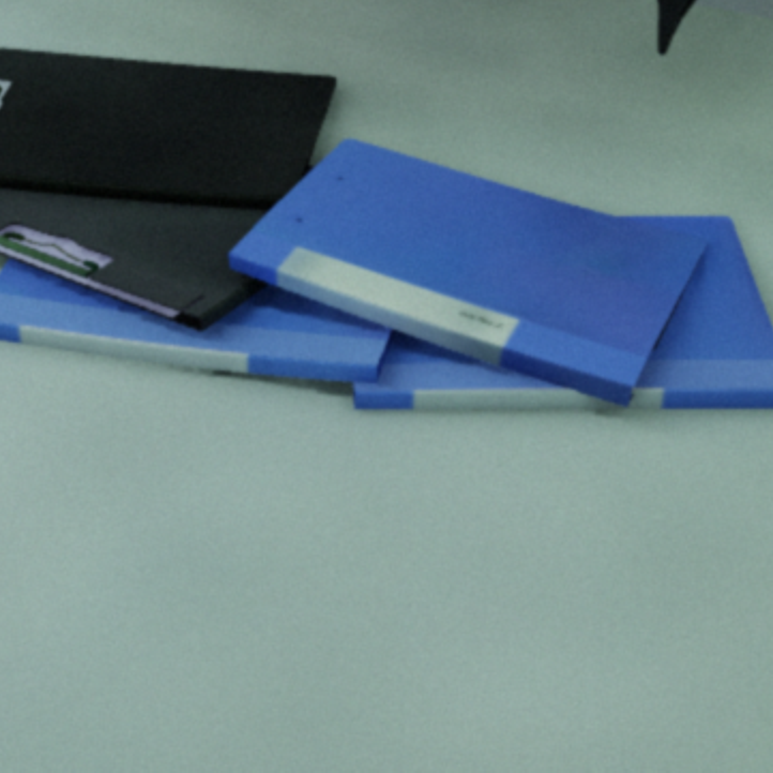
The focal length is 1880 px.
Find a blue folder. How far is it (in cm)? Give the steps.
Position in the image: (581, 302)
Edges: (280, 200), (667, 323)
Size in the image = sqrt((667 - 280)^2 + (323 - 200)^2) = 406 px
True size: about 30.6 cm
Depth = focal length * true size / size in the image = 1880 * 30.6 / 406 = 141.7 cm
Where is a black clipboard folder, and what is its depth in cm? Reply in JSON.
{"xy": [185, 245], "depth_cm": 145.2}
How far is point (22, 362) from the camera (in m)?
1.38
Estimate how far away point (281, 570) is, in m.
1.21
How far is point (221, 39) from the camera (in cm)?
174.8
